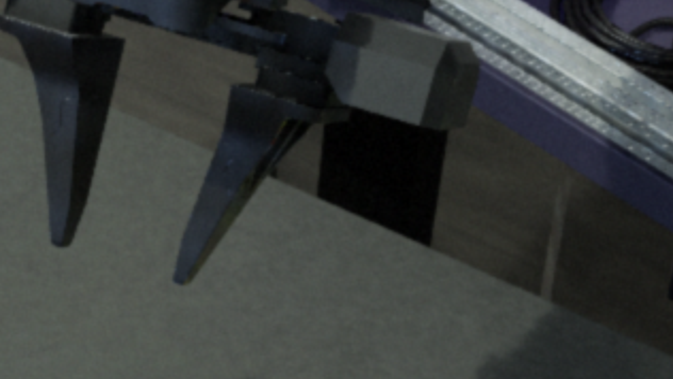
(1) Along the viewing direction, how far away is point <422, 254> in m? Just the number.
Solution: 1.21
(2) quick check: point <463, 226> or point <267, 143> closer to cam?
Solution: point <267, 143>
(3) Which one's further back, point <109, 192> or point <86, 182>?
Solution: point <109, 192>
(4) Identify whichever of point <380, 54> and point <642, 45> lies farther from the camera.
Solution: point <642, 45>
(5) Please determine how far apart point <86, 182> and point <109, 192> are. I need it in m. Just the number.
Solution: 0.33
